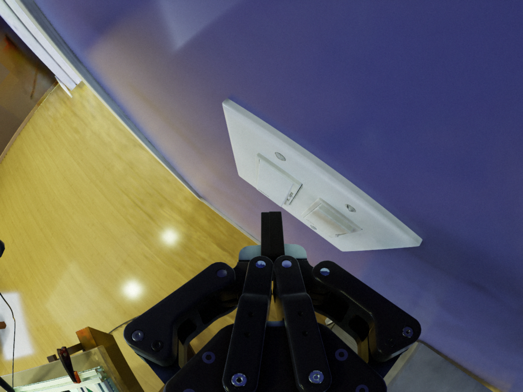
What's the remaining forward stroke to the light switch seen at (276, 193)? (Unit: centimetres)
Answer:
3.3 centimetres
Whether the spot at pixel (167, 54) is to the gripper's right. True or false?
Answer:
false
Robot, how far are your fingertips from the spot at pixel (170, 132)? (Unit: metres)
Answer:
0.231 metres
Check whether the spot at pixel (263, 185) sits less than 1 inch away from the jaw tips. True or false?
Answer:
false
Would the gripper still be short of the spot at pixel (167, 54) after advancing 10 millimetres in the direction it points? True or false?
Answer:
true
